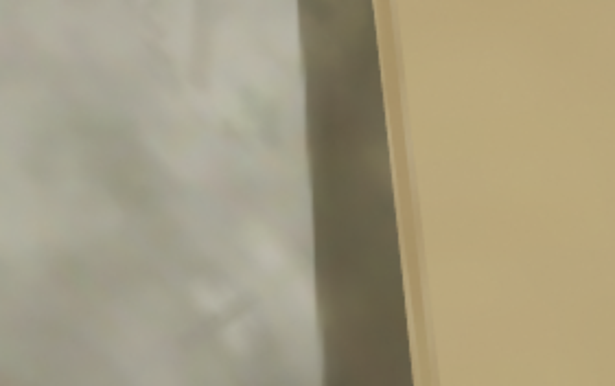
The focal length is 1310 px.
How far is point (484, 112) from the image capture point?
0.276 ft

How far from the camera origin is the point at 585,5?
0.09 meters

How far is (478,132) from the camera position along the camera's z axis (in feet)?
0.27

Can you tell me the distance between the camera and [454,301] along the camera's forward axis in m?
0.08

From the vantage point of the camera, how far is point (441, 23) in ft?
0.29

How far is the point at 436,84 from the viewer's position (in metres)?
0.09

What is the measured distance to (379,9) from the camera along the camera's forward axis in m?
0.10

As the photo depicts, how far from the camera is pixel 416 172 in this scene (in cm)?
8.2

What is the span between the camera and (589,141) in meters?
0.08
